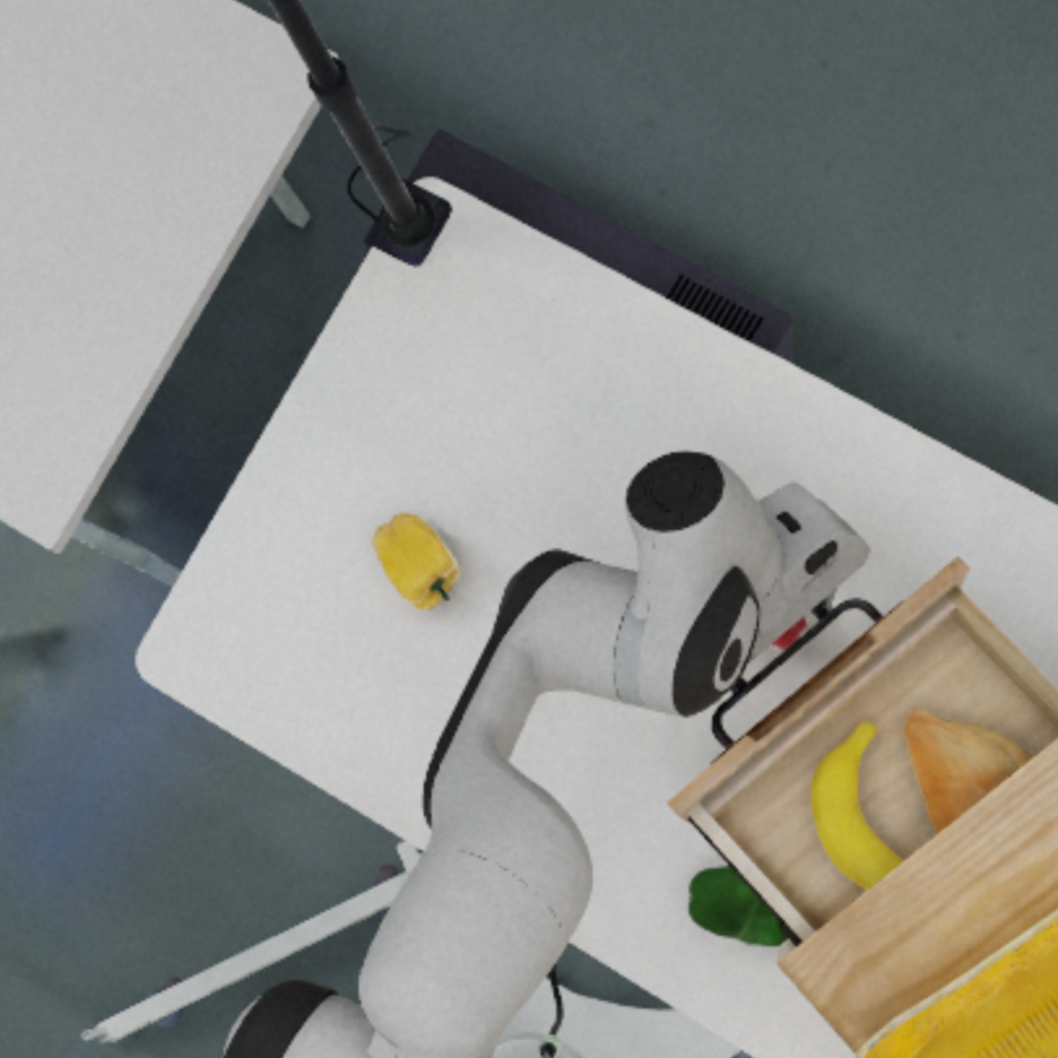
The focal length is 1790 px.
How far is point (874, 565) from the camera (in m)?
1.737
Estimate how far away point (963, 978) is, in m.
1.313
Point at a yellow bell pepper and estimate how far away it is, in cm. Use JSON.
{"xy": [419, 544], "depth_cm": 176.1}
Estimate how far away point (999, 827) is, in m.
1.385
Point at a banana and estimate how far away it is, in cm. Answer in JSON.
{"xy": [835, 778], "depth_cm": 149.3}
